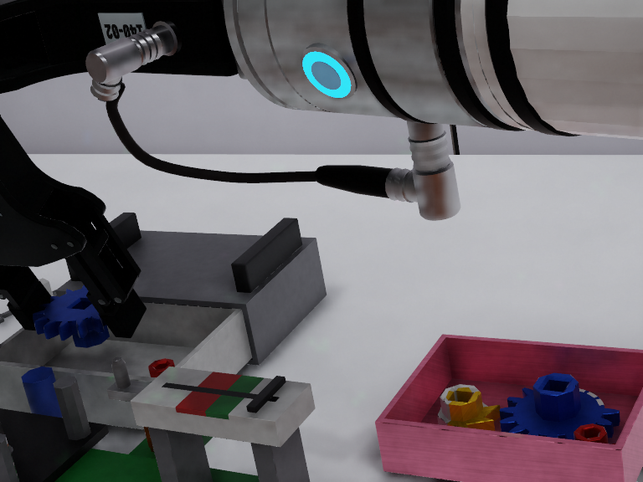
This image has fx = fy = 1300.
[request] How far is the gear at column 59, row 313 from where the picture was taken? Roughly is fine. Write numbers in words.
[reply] sixty-one centimetres
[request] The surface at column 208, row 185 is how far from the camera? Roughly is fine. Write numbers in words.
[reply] eighty-nine centimetres
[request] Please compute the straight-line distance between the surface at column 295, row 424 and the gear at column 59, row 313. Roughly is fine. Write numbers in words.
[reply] twenty-three centimetres
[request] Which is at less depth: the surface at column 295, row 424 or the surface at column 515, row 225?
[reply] the surface at column 295, row 424
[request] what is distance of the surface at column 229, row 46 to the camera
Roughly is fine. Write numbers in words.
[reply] thirty-three centimetres
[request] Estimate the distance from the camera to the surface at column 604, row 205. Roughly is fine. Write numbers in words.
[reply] seventy-four centimetres
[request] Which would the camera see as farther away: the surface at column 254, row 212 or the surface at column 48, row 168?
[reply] the surface at column 48, row 168
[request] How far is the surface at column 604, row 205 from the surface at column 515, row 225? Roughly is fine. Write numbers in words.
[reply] five centimetres
